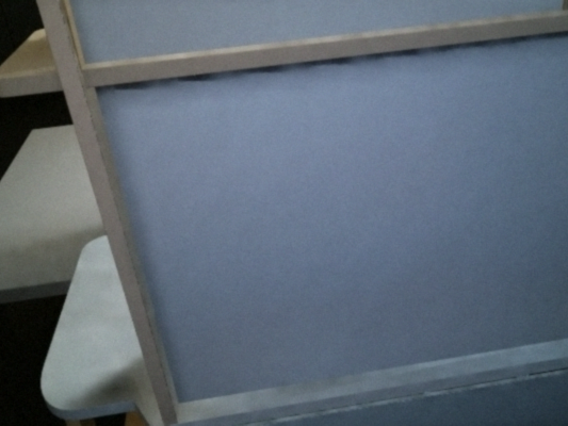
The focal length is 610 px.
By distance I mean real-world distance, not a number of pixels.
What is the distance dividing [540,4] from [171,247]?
0.27 meters

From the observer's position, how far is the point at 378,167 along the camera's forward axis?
393 millimetres

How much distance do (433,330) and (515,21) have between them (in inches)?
9.28

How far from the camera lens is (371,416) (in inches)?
18.41

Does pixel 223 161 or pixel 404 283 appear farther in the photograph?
pixel 404 283

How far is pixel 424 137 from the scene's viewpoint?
1.267 feet

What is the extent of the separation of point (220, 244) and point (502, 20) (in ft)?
0.72

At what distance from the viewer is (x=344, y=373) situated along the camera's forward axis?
0.47 meters

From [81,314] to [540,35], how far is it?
17.74 inches

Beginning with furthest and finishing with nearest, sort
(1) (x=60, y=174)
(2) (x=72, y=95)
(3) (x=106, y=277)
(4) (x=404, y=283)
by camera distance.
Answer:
(1) (x=60, y=174) > (3) (x=106, y=277) > (4) (x=404, y=283) > (2) (x=72, y=95)

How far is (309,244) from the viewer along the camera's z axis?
41.4cm

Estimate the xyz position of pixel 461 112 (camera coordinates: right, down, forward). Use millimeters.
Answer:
(112, -63, 381)

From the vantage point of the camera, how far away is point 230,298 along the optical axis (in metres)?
0.43

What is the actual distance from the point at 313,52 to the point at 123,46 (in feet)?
0.34

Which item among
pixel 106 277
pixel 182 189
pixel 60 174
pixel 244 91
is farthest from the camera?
pixel 60 174

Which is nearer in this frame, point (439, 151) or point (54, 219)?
point (439, 151)

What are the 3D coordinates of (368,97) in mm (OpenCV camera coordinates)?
(51, -70, 369)

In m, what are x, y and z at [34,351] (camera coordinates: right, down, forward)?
(-0.560, 0.313, 1.383)

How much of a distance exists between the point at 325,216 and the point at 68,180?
84.2 centimetres

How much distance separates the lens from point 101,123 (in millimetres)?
351

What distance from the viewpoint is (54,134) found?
1344 millimetres

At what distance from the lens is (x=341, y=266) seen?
426 millimetres

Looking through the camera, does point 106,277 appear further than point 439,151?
Yes
